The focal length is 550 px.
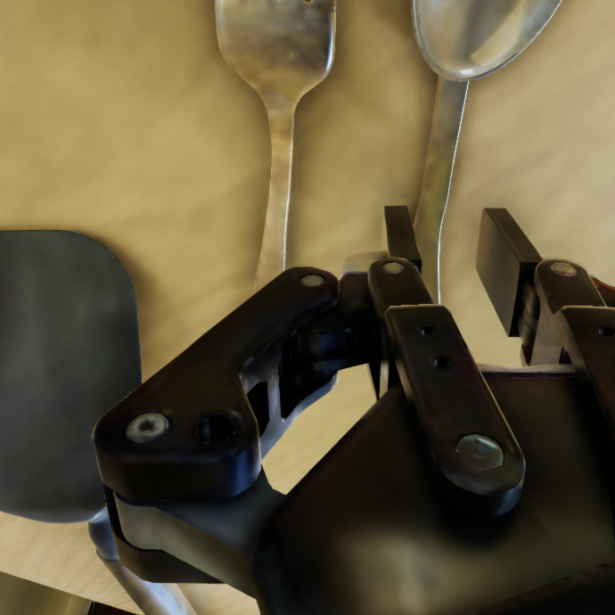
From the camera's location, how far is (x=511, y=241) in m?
0.140

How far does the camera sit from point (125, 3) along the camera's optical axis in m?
0.134

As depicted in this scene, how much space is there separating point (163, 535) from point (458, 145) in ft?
0.405

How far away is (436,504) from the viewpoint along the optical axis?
0.075m

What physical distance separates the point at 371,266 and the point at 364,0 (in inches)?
2.65

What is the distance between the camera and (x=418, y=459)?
8.2 cm

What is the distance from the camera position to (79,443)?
0.216m

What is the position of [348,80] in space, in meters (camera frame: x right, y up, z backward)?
(0.012, 0.062, -0.144)

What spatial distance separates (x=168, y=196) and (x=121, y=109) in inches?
1.19

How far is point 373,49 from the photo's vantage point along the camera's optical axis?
0.137 metres

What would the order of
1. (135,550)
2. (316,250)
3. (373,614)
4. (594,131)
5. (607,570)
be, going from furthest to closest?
(316,250), (594,131), (135,550), (373,614), (607,570)

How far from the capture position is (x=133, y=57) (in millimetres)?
144

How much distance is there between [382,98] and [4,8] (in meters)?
0.099

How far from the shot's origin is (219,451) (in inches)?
3.20

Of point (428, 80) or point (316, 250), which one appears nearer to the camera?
point (428, 80)

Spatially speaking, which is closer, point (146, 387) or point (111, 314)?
point (146, 387)

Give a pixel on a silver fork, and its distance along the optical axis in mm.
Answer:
(294,56), 122 mm

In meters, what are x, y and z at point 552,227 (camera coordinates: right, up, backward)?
(0.081, 0.027, -0.175)
